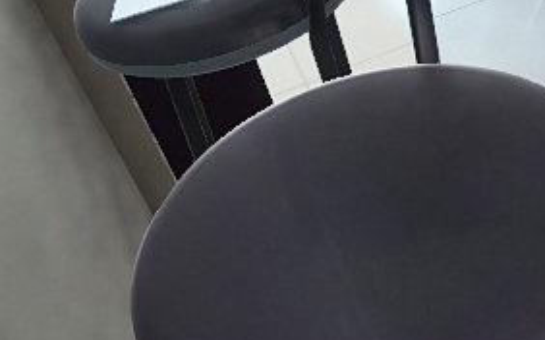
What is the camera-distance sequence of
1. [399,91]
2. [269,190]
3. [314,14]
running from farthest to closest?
[314,14], [399,91], [269,190]

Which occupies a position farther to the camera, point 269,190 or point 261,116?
point 261,116

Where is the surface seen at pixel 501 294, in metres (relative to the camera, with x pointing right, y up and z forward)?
(0.127, -0.069, 0.464)

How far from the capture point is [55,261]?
111.3 centimetres

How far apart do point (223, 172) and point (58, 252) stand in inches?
22.38

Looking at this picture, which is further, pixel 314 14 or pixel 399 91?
pixel 314 14

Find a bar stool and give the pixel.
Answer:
[503,238]

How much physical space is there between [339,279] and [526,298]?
11.1 centimetres

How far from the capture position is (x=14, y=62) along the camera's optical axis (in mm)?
1255

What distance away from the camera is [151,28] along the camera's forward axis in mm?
847

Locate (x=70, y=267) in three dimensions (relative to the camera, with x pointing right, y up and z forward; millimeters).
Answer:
(-256, -125, 1162)

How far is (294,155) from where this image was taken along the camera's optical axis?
24.07 inches

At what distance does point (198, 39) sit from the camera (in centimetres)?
81.8

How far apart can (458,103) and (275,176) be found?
0.463 ft

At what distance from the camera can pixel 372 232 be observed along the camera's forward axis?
52.4cm

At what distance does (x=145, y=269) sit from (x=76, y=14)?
1.447 ft

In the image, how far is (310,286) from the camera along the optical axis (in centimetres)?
51.0

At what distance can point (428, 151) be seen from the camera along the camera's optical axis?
0.565m
